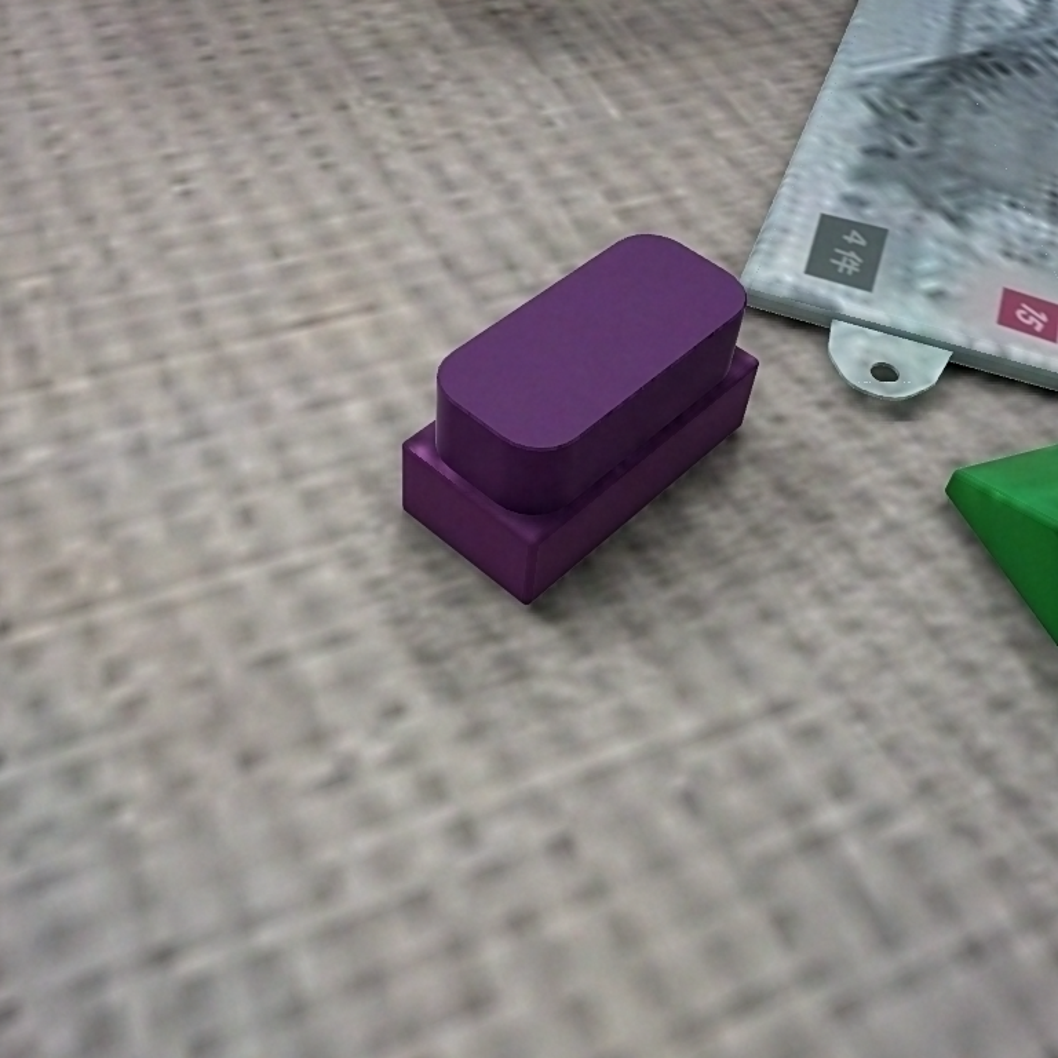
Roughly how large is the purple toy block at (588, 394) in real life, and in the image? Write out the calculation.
Real size: about 7.2 cm
Edge pixels: (429, 530), (731, 274)
Apparent size = sqrt((731 - 429)^2 + (530 - 274)^2) = 396 px
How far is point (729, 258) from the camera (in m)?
0.291
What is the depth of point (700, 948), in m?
0.188
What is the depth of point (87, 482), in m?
0.235
